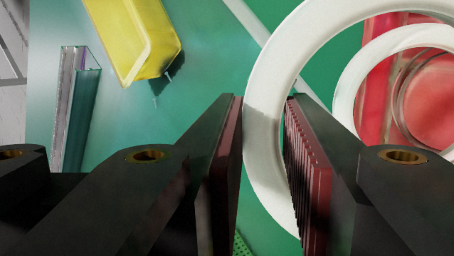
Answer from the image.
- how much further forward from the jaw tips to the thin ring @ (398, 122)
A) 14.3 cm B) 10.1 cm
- A)
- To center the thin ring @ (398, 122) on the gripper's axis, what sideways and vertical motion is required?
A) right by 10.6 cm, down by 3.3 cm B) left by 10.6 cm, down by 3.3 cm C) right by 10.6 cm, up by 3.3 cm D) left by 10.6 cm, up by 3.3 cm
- A)
